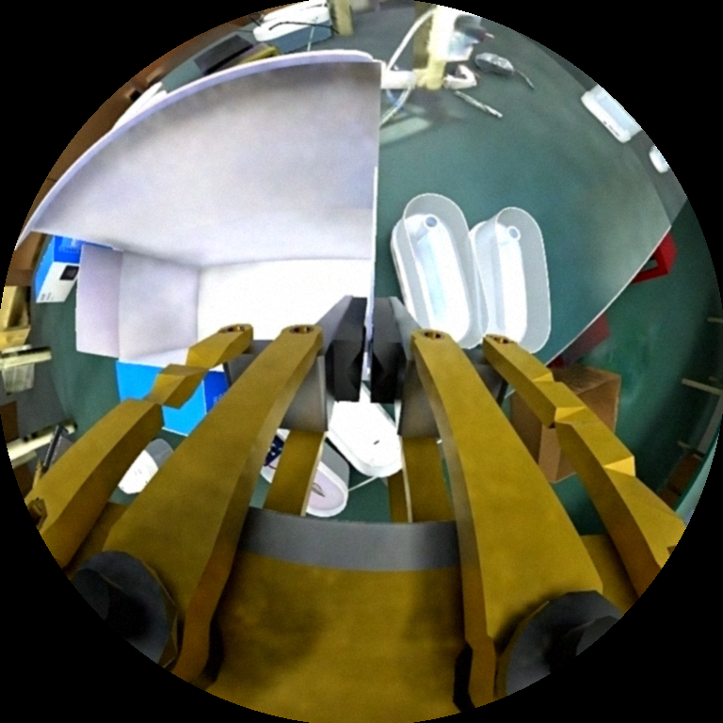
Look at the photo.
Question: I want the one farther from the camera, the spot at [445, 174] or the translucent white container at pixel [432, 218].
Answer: The spot at [445, 174].

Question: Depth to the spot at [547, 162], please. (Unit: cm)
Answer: 27 cm.

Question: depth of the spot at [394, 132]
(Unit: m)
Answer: 0.28 m.

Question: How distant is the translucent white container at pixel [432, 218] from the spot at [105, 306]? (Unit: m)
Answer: 0.31 m.

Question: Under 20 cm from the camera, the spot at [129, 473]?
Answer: No.

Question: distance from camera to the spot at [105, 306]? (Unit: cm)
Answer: 11 cm.

